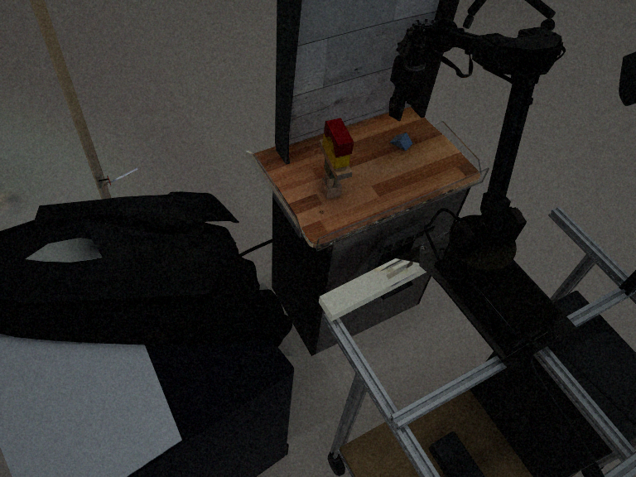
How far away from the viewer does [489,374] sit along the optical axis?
828mm

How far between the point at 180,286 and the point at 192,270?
1.42 inches

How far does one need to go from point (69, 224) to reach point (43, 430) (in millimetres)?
352

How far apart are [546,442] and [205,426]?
2.108 ft

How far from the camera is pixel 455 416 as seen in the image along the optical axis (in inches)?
46.22

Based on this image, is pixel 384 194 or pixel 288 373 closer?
pixel 288 373

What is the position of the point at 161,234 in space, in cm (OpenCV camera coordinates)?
(-27.2, -0.6, 93.9)

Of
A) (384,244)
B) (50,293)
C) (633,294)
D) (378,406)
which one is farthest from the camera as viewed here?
(384,244)

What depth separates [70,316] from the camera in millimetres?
869

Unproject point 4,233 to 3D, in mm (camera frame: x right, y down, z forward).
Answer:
(-562, -10, 971)

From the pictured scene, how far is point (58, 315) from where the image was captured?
869 millimetres

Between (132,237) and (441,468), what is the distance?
0.754 m

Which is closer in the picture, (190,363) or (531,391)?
(190,363)

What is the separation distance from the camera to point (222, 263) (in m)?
0.924

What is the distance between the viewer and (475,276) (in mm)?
854

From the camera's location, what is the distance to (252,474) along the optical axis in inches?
47.13

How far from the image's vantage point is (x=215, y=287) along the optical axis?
2.946ft
